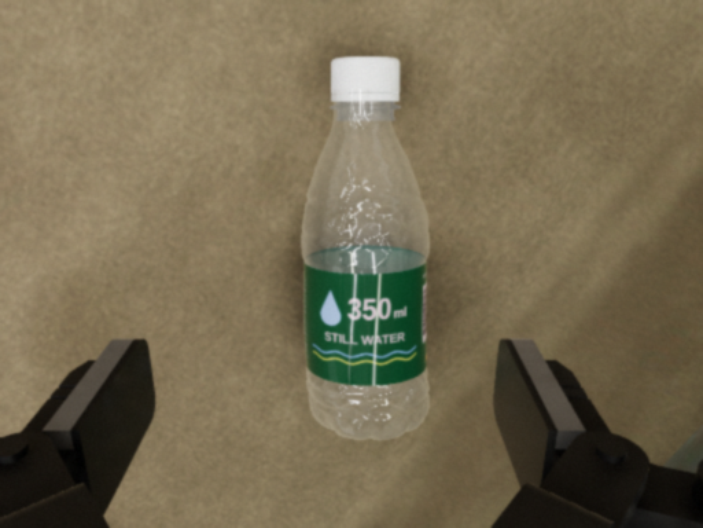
Prompt: the surface at (305,498) or the clear plastic bottle near (352,274) nearer to camera
A. the clear plastic bottle near (352,274)
B. the surface at (305,498)
Response: A

Prompt: the surface at (309,109) or the surface at (74,400) nearer to camera
A. the surface at (309,109)
B. the surface at (74,400)
Response: B

Prompt: the surface at (639,224) or the surface at (80,114) nearer to camera
A. the surface at (80,114)
B. the surface at (639,224)
Response: A

Prompt: the surface at (19,490) or the surface at (300,256) nearer to camera
A. the surface at (300,256)
B. the surface at (19,490)
Response: B

